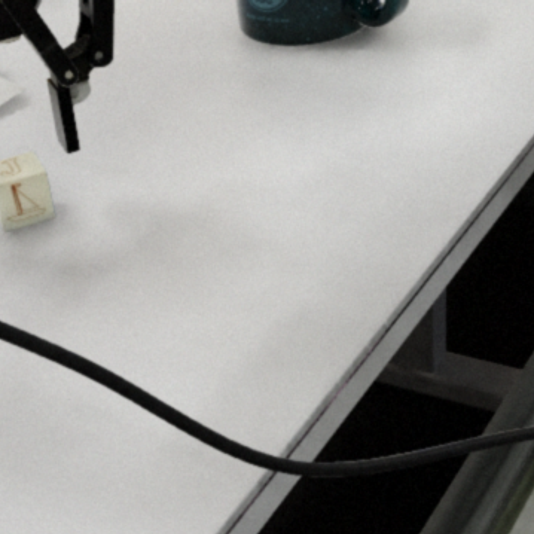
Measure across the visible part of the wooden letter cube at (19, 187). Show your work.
True span ~ 3.9 cm
Opposite edges: (11, 157), (29, 225)
Span in the image = sqrt((29 - 11)**2 + (225 - 157)**2) = 70 px
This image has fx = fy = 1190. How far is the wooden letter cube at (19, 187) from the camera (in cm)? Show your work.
Depth = focal length * true span / span in the image = 1190 * 3.9 / 70 = 66.3 cm
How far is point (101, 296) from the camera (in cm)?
58.7
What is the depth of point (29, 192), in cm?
64.6
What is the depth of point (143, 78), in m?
0.807
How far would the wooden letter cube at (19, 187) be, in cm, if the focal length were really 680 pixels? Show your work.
Depth = focal length * true span / span in the image = 680 * 3.9 / 70 = 37.9 cm
